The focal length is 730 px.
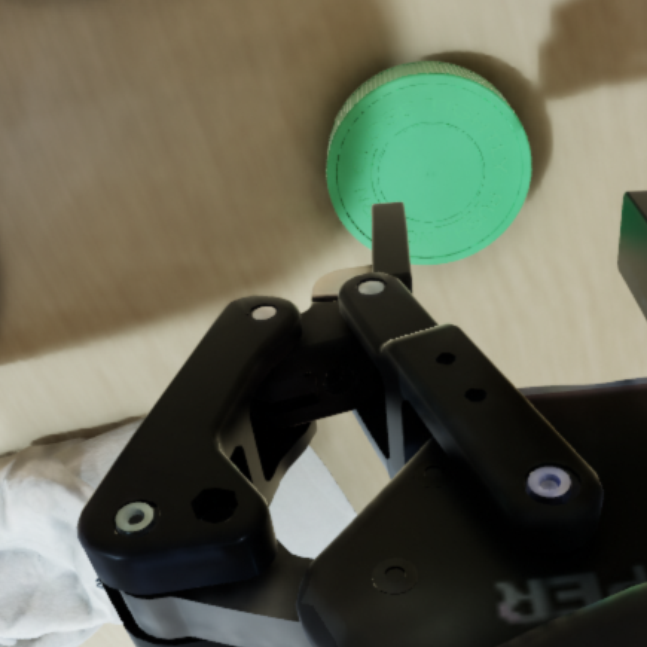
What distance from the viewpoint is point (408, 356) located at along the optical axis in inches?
3.95

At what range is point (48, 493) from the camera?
29.9 centimetres

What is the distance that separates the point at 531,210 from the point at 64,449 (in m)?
0.228

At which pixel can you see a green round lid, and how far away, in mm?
(451, 179), 238 mm

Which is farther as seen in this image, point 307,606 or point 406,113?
point 406,113

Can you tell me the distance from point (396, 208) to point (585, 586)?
10.4cm

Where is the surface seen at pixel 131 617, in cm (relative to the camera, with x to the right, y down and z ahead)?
(-2.7, 4.1, 9.4)

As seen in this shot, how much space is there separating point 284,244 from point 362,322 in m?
0.161

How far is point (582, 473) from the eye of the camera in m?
0.077

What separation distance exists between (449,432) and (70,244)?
22.6cm

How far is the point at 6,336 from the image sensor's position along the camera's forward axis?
302 millimetres

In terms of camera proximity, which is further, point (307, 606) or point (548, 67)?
point (548, 67)

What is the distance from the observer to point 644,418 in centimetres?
9.3

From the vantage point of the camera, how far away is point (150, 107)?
24.6 centimetres

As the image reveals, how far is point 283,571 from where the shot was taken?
8.7 centimetres

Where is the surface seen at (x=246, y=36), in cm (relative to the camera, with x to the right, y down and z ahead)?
(-2.8, -9.6, 23.2)

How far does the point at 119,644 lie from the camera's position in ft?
1.405
